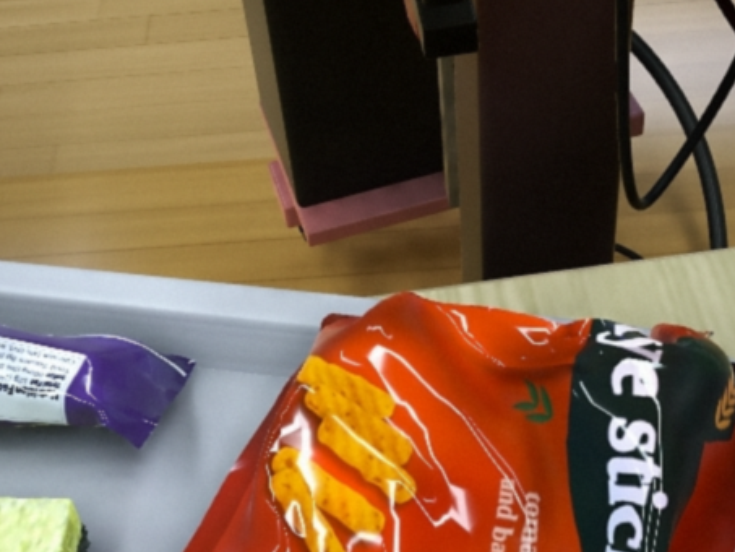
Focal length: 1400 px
Answer this for the image: the purple snack bar at (107, 392) closer to the camera than the surface at (696, 544)? Return a boolean.
false
From this vantage point, how far off is the surface at (210, 310)? In cm, please. Roughly is fine. Use a full sentence.
The camera's distance to the surface at (210, 310) comes out to 40 cm.
In terms of distance to the camera, which is greater: the surface at (685, 319) or the surface at (708, 495)? Use a full sentence.
Of the surface at (685, 319) and the surface at (708, 495), the one sitting further away is the surface at (685, 319).
